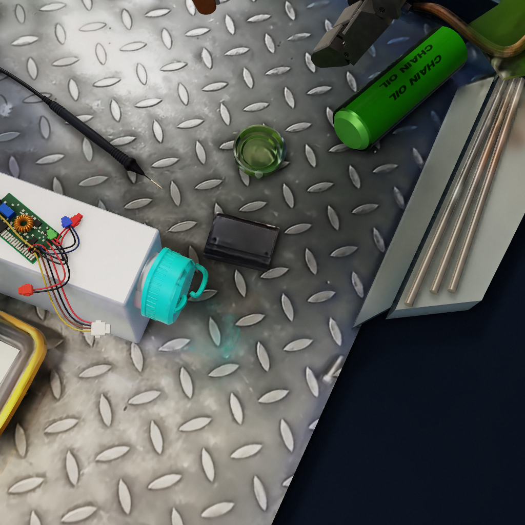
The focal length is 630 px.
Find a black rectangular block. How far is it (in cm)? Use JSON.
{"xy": [237, 242], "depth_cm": 54.8}
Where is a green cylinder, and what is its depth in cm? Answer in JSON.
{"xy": [359, 114], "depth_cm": 56.4}
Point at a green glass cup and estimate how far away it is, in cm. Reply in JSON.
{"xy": [254, 153], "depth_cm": 59.1}
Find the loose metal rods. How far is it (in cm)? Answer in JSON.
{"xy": [514, 91], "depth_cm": 63.7}
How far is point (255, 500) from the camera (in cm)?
48.8
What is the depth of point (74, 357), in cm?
51.2
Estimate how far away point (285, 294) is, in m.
0.549
